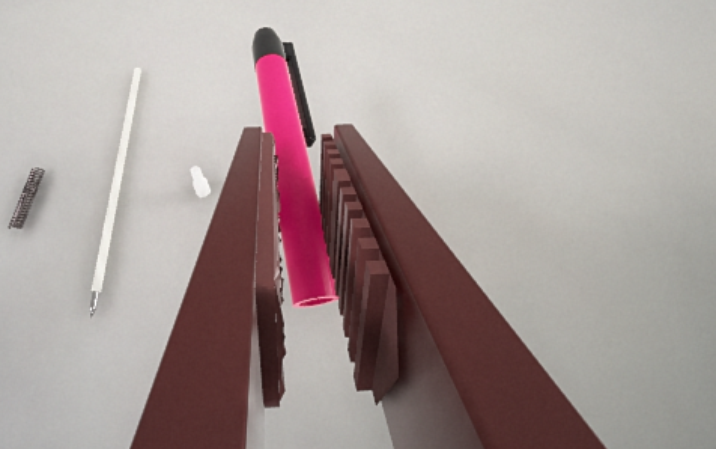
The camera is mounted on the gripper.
The small metal spring at 30,187 closer than 0.2 m to the lens? Write 1 for yes and 0 for no. 1
What's the depth to the white ink refill at 134,89, in m? 0.132 m
Distance from camera to the spot at pixel 125,181: does it exceed 0.07 m? Write 1 for yes and 0 for no. 1
How far is the spot at pixel 471,163 located from the small metal spring at 30,187, in m? 0.172 m
Give the 3D distance separating the white ink refill at 134,89 and the spot at pixel 182,67. Give it in m. 0.025 m
Need depth of the spot at pixel 707,317 from the camera. Give it in m. 0.154 m
What distance separates the spot at pixel 500,95 from the camera, in m? 0.177 m
